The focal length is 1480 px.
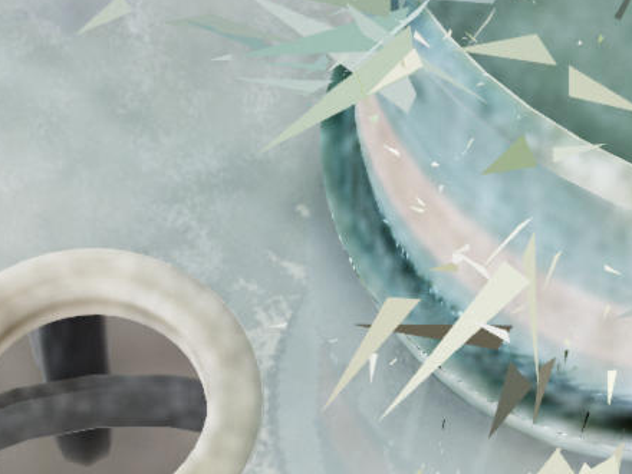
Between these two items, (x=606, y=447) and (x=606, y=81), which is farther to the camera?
(x=606, y=447)

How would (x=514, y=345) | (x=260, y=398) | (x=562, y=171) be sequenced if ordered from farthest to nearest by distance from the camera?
(x=260, y=398) > (x=514, y=345) > (x=562, y=171)

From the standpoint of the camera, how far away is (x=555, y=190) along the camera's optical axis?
22.1 cm

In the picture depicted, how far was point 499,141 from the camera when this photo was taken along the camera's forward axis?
22.2cm

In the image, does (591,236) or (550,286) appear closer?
(591,236)

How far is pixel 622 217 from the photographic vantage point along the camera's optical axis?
0.22 metres

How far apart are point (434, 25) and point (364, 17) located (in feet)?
0.07

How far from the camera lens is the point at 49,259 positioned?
1.017 ft

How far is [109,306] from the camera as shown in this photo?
1.027ft

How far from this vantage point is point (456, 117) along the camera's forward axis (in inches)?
8.97

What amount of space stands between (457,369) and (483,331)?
30 mm

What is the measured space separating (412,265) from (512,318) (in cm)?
2.9

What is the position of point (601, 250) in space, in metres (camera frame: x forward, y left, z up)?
(0.229, -0.044, -0.002)

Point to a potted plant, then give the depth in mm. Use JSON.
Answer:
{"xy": [526, 107], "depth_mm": 213}

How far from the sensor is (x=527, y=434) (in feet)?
0.97

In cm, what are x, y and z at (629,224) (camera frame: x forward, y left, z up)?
(21.9, -4.7, 0.2)

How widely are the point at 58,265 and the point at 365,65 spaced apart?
136 mm

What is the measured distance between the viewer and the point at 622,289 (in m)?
0.24
